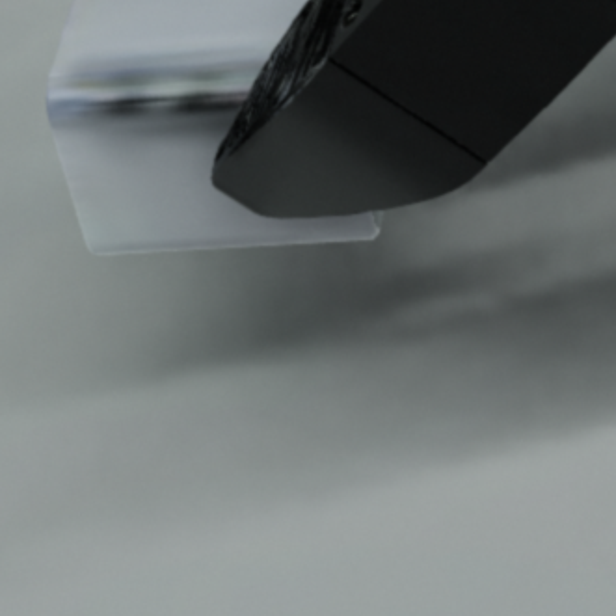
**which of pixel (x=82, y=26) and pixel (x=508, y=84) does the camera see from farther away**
pixel (x=82, y=26)

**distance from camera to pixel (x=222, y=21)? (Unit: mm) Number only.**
377

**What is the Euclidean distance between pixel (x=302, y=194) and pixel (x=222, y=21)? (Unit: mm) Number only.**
35

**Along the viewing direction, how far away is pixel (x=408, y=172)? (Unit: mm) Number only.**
336

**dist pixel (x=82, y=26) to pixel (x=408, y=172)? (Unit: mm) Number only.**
72

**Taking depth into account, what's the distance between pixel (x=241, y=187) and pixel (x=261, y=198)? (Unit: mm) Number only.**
3

